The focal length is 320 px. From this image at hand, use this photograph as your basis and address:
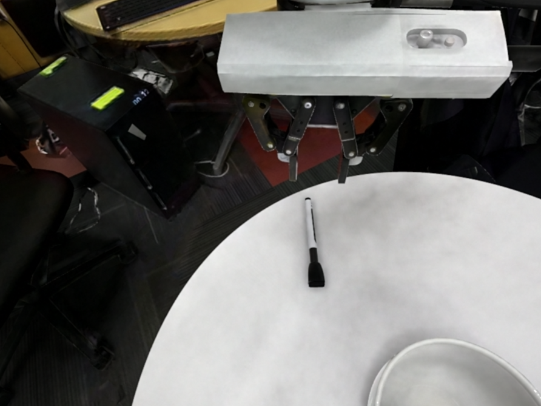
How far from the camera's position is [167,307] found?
1.141 meters

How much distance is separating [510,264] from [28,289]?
4.137ft

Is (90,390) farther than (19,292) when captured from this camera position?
Yes

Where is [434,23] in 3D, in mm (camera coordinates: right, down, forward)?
(77, -85, 152)

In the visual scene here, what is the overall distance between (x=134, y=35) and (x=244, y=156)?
75.8cm

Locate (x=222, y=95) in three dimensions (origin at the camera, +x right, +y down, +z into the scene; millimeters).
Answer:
(-273, -608, 1798)

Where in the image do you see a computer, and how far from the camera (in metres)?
[87,112], 0.976 metres

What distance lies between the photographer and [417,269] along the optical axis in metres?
0.378

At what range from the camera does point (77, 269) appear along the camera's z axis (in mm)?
1136

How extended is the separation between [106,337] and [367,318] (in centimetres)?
106.2

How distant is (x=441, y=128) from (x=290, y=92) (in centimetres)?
60.7

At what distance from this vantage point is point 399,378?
0.305 m

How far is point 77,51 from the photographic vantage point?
1154mm

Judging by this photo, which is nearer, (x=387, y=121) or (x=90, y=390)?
(x=387, y=121)

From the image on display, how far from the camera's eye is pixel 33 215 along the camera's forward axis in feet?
2.698

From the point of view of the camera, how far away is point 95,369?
1.048 metres

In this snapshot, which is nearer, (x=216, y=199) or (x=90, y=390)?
(x=90, y=390)

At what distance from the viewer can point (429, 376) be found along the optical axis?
30.5 centimetres
